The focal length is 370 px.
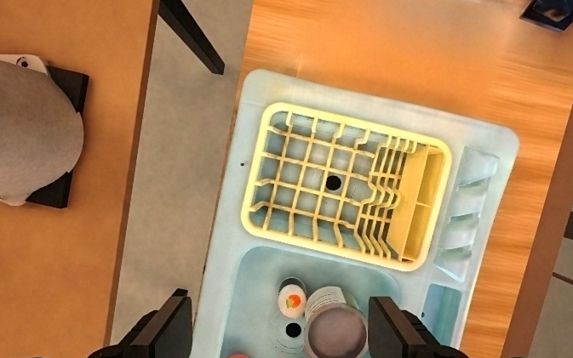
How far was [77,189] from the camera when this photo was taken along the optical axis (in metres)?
0.471

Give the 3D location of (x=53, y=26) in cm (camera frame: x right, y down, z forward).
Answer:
(-29.0, -19.0, 46.0)

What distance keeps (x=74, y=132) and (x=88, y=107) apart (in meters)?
0.041

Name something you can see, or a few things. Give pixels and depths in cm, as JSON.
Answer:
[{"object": "yellow dish rack", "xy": [417, 202], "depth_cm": 35.0}]

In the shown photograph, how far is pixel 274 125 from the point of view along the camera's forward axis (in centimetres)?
40.5

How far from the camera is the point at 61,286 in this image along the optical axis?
18.87 inches

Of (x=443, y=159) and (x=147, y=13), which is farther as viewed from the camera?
(x=147, y=13)

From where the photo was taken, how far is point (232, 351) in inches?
16.65

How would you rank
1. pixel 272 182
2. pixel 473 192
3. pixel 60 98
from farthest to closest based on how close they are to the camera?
1. pixel 60 98
2. pixel 272 182
3. pixel 473 192

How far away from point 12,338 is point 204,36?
0.681 meters

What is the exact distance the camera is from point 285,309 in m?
0.383

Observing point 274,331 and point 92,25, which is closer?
point 274,331

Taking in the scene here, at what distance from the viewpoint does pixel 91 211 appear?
1.552 ft

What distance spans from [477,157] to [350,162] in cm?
12.3

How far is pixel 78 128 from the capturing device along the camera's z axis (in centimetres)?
44.9

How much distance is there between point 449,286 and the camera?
361 mm

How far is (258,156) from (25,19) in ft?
1.196

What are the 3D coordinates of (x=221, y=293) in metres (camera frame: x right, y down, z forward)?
(-0.064, 0.115, 0.363)
